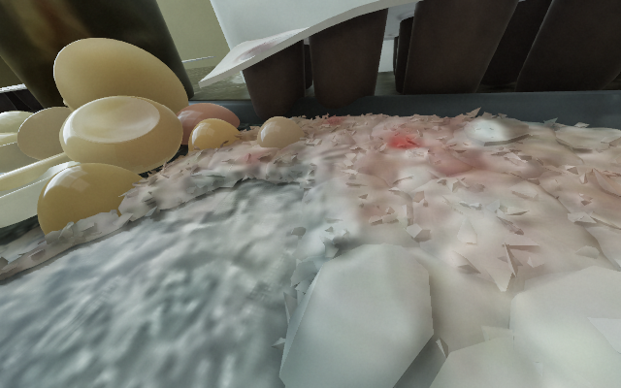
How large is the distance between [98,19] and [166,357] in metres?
0.285

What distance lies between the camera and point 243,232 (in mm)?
64

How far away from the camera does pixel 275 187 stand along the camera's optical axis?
3.16 inches

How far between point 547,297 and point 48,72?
33.7 cm

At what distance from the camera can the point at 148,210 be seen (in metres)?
0.076

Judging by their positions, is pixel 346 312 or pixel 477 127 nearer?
pixel 346 312

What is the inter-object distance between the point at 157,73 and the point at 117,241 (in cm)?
12.7

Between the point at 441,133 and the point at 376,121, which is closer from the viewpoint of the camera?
the point at 441,133

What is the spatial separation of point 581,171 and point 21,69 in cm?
37.2

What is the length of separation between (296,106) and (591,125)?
12.8cm

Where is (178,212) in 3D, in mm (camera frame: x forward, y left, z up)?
(76, 46, -7)

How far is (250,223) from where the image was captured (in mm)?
66

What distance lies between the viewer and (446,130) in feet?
0.283

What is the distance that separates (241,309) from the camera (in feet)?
0.148

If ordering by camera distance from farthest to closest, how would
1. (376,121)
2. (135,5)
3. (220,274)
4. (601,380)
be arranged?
1. (135,5)
2. (376,121)
3. (220,274)
4. (601,380)

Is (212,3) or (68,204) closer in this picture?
(68,204)

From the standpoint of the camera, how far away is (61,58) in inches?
4.38

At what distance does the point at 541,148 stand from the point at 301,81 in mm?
116

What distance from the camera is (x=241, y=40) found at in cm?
30.1

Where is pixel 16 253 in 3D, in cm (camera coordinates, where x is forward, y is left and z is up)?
(7.0, 9.5, -1.9)

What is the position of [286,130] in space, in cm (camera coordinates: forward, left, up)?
(9.6, 1.1, 2.8)

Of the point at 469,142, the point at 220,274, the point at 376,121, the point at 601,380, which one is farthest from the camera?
the point at 376,121

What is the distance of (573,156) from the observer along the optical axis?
62mm
